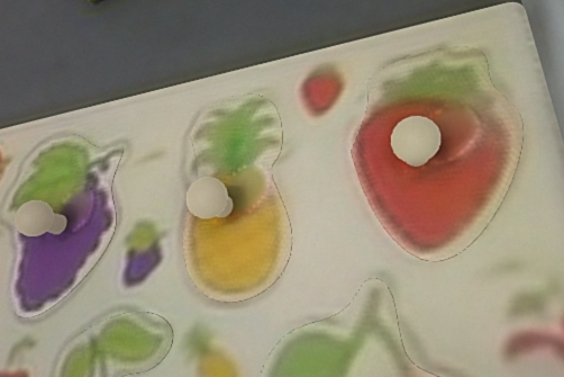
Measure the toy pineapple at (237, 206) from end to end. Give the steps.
True span ≈ 6.8 cm
Endpoints: (237, 94), (237, 301)
Span in the image = 301 - 94 = 207 px
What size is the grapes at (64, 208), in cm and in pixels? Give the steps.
True span ≈ 6.3 cm
Endpoints: (55, 304), (71, 135)
Span in the image = √((71 - 55)² + (304 - 135)²) = 170 px
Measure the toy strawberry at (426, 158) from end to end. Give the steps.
True span ≈ 4.6 cm
Endpoints: (363, 190), (518, 112)
Span in the image = √((518 - 363)² + (190 - 112)²) = 174 px
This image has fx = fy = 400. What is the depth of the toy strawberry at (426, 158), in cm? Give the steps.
Depth = focal length × true span / span in the image = 400 × 4.6 / 174 = 10.6 cm
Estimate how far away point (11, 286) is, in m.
0.140
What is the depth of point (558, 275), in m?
0.092
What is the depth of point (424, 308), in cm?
9.8
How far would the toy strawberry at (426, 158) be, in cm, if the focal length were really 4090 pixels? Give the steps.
Depth = focal length × true span / span in the image = 4090 × 4.6 / 174 = 108.1 cm
